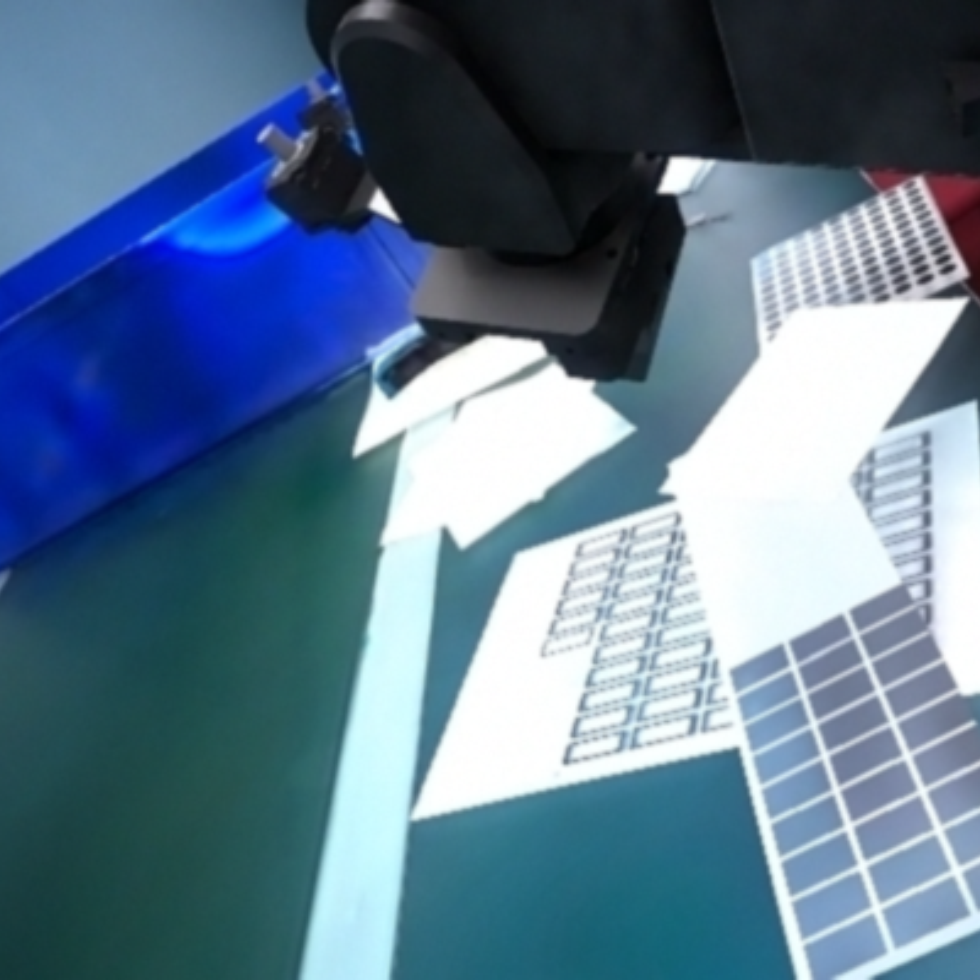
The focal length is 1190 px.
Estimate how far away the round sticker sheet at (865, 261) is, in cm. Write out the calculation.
Real size ≈ 11.5 cm
Edge pixels: (757, 312), (945, 225)
Size in pixels = sqrt((945 - 757)^2 + (312 - 225)^2) = 207 px
Distance from the camera = focal length * real size / size in pixels = 1190 * 11.5 / 207 = 66.1 cm
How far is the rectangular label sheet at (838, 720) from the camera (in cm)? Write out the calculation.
Real size ≈ 8.1 cm
Edge pixels: (740, 745), (957, 690)
Size in pixels = sqrt((957 - 740)^2 + (745 - 690)^2) = 224 px
Distance from the camera = focal length * real size / size in pixels = 1190 * 8.1 / 224 = 43.0 cm
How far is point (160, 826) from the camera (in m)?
0.60
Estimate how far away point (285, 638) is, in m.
0.69
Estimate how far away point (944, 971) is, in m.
0.33
